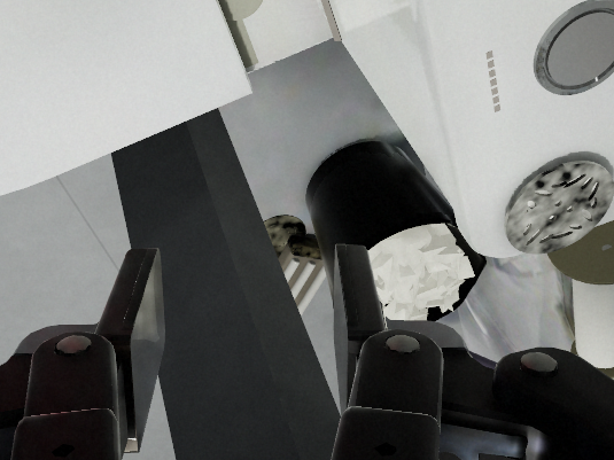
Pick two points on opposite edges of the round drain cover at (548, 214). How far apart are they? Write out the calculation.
Real size ≈ 8.1 cm
Edges: (511, 244), (605, 169)
Size in pixels = √((605 − 511)² + (244 − 169)²) = 120 px
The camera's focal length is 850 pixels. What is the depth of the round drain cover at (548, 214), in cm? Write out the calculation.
Depth = focal length × real size ÷ size in pixels = 850 × 8.1 ÷ 120 = 57.4 cm
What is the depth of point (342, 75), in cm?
143.1
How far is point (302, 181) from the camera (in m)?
1.56
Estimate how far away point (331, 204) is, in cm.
145.2
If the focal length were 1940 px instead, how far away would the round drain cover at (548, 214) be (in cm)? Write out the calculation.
Depth = focal length × real size ÷ size in pixels = 1940 × 8.1 ÷ 120 = 130.9 cm
